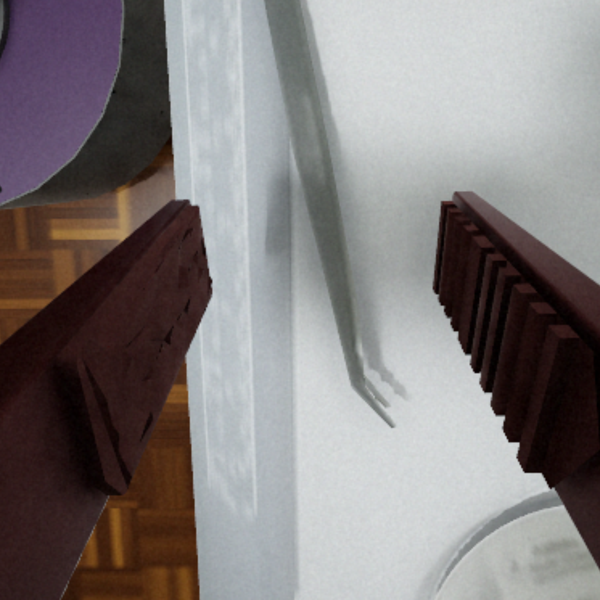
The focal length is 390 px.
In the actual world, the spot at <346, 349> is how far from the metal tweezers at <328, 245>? about 27 millimetres
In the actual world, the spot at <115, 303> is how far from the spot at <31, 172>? about 627 millimetres
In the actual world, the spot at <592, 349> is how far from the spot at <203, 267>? about 64 millimetres
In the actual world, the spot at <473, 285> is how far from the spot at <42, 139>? about 636 millimetres
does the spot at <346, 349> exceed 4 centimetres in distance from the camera yes
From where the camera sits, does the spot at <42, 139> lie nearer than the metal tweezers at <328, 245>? no
